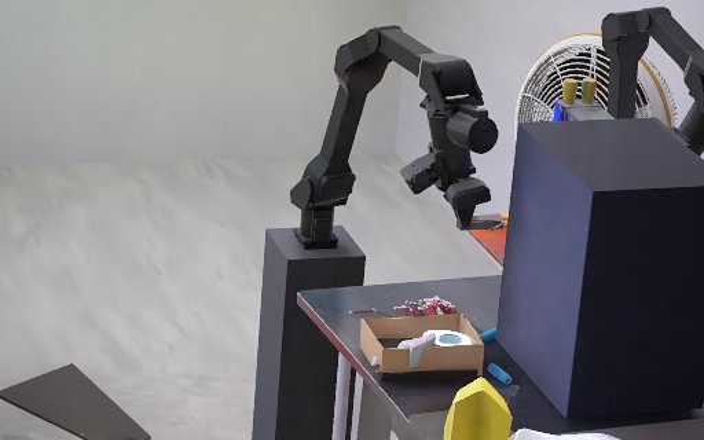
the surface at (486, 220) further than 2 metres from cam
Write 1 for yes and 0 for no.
1
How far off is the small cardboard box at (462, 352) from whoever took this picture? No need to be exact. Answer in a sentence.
From where the picture was taken, the small cardboard box at (462, 352) is about 3.8 metres away.
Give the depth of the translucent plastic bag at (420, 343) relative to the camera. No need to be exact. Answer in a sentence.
In this image, the depth of the translucent plastic bag at (420, 343) is roughly 3.8 metres.
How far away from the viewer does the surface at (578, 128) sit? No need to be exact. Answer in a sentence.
From where the picture was taken, the surface at (578, 128) is about 3.8 metres away.
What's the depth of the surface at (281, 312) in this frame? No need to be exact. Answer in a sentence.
The depth at the surface at (281, 312) is 4.3 metres.
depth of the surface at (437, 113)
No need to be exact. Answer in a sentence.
From the lens, the surface at (437, 113) is about 3.9 metres away.
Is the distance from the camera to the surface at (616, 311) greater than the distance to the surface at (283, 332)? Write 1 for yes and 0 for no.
0
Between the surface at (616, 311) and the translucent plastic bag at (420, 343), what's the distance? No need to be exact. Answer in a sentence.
The actual distance between the surface at (616, 311) and the translucent plastic bag at (420, 343) is close to 0.3 metres.
